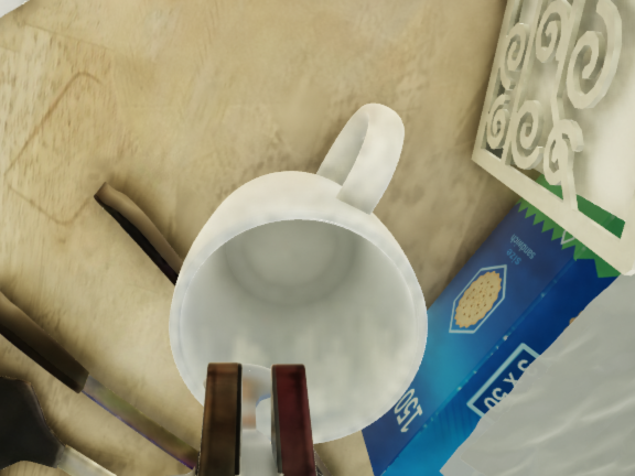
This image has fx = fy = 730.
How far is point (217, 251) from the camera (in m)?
0.356
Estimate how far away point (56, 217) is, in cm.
37.2
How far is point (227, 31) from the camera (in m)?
0.340
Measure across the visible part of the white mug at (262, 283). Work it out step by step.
Real size ~ 8.5 cm
Opposite edges: (173, 294), (410, 265)
Apparent size = sqrt((410 - 173)**2 + (294 - 265)**2) = 239 px
